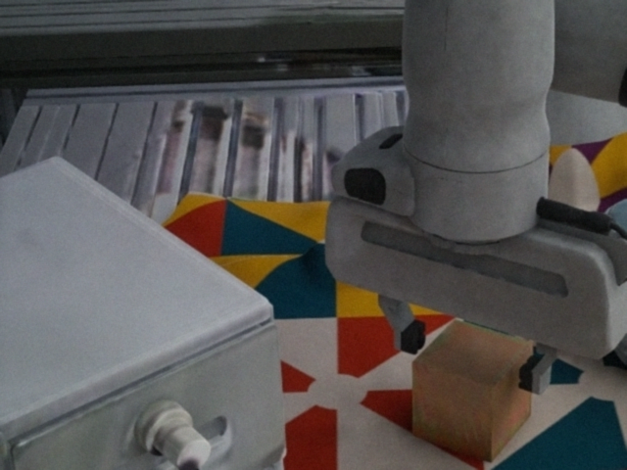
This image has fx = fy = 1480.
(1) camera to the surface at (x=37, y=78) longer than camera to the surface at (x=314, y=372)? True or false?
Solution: true
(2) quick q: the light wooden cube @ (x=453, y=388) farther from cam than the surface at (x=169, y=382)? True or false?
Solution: true
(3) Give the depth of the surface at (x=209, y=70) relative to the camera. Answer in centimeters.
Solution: 198
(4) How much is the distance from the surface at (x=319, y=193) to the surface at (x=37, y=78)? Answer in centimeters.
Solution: 76
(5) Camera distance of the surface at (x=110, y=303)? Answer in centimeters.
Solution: 79
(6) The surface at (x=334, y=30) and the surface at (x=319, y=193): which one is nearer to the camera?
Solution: surface at (x=319, y=193)
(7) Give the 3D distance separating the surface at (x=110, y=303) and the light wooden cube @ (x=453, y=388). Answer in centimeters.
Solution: 27
